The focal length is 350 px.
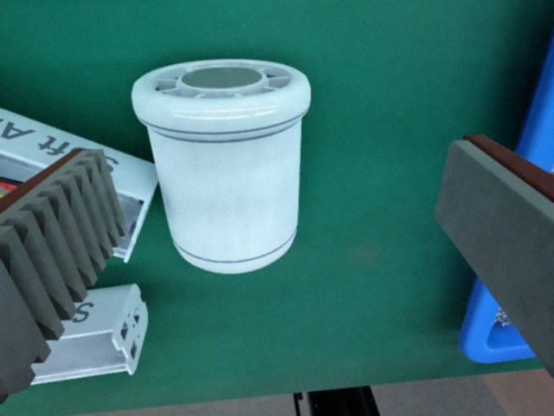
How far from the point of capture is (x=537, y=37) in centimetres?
14.4

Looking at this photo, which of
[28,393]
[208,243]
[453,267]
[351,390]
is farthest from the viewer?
[351,390]

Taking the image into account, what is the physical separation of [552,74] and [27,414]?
34.3cm

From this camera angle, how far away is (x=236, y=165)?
102mm

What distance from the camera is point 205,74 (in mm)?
113

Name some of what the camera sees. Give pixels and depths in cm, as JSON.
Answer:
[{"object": "white cylinder", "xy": [235, 159], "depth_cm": 10.1}]

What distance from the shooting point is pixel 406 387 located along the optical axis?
5.371 feet

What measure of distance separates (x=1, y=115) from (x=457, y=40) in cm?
16.7

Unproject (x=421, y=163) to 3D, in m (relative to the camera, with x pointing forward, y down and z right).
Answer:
(0.168, -0.021, 0.069)

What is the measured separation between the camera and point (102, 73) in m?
0.134

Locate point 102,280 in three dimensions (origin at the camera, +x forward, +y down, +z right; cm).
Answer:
(18.5, 3.8, -9.2)

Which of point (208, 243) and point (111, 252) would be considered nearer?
point (111, 252)

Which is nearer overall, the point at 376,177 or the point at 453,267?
the point at 376,177

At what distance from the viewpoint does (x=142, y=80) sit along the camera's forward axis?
0.353ft

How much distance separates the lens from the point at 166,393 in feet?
0.791

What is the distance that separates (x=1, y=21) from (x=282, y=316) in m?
0.187

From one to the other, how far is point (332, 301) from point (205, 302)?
7.5cm

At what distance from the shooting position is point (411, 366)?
0.254m
